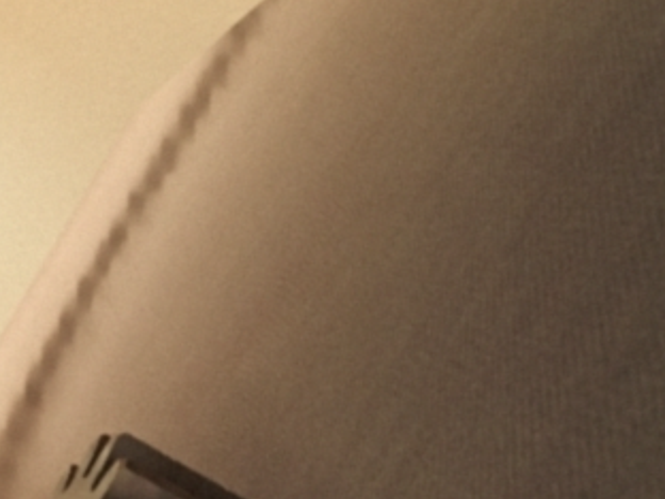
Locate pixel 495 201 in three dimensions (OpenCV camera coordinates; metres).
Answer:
(0.021, -0.006, 0.154)

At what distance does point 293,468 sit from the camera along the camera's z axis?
16.4 centimetres

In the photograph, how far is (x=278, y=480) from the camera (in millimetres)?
166

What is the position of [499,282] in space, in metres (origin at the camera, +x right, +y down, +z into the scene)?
(0.019, 0.004, 0.139)

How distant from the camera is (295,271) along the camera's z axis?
0.738 ft

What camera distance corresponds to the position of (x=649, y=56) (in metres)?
0.139

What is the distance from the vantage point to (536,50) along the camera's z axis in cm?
17.5

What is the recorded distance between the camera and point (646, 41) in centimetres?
14.2

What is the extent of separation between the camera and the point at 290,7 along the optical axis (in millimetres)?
458

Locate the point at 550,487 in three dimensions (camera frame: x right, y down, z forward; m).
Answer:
(0.019, 0.022, 0.104)

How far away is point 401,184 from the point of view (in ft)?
0.641

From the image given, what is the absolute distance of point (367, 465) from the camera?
14.1cm
